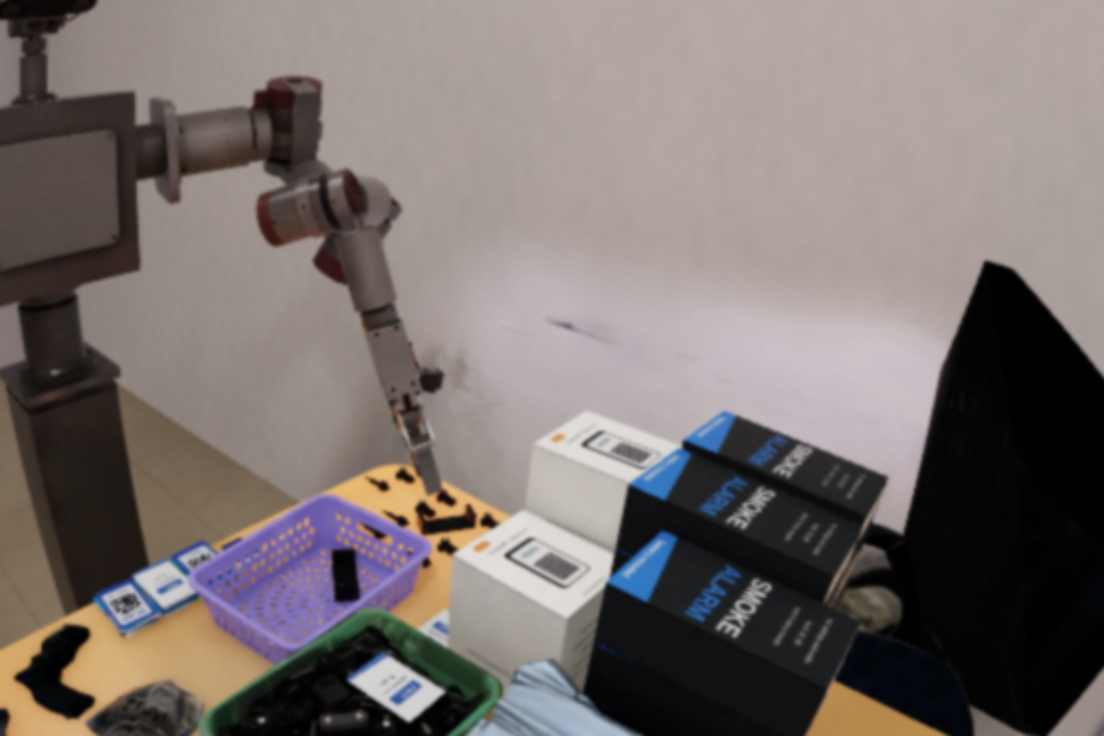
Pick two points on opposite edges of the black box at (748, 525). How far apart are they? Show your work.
Actual size ≈ 19.4 cm
Endpoints: (625, 494), (852, 551)
Size in pixels = √((852 − 625)² + (551 − 494)²) = 234 px
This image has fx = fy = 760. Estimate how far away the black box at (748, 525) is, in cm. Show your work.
Distance = focal length × actual size / size in pixels = 760 × 19.4 / 234 = 63.0 cm
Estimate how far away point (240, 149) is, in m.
1.06
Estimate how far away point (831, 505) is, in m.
0.63
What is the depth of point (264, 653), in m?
0.75
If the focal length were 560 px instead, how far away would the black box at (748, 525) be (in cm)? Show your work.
Distance = focal length × actual size / size in pixels = 560 × 19.4 / 234 = 46.4 cm
